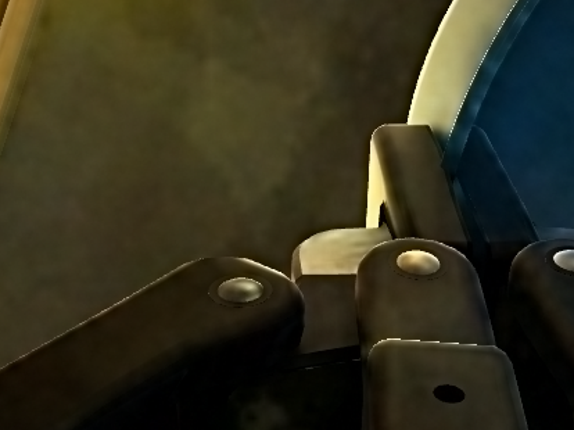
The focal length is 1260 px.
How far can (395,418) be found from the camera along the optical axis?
94mm

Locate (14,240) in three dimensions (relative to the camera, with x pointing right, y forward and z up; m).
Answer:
(-0.072, 0.328, -0.007)

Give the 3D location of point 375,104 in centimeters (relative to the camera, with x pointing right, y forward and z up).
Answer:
(2.4, 35.0, 3.0)

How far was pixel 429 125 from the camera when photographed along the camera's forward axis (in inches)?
6.57

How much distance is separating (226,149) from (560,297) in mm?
225

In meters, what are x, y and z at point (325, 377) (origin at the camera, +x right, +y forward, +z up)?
(0.004, 0.121, -0.016)

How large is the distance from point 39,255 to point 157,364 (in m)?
0.231

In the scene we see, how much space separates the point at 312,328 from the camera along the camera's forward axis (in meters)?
0.125

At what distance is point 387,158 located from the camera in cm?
15.6

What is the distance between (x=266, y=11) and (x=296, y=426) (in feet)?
0.718

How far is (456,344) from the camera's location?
104 millimetres

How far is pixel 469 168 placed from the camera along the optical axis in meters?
0.154

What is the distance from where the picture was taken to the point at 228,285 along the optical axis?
0.119 metres

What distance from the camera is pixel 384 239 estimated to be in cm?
14.2

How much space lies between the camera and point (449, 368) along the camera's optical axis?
3.95 inches
